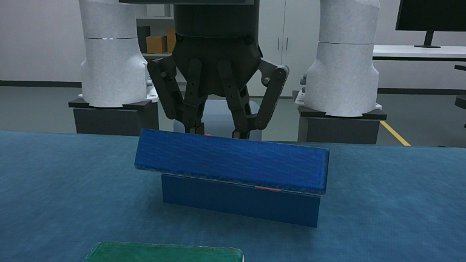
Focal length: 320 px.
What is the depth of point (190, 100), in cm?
29.4
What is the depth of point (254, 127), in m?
0.29
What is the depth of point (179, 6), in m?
0.25
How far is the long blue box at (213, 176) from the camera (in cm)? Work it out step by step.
True size ≈ 15.8 cm
Edges: (135, 168), (326, 188)
Size in the image = √((326 - 135)² + (188 - 168)²) = 192 px
Depth = focal length · true size / size in the image = 320 · 15.8 / 192 = 26.3 cm
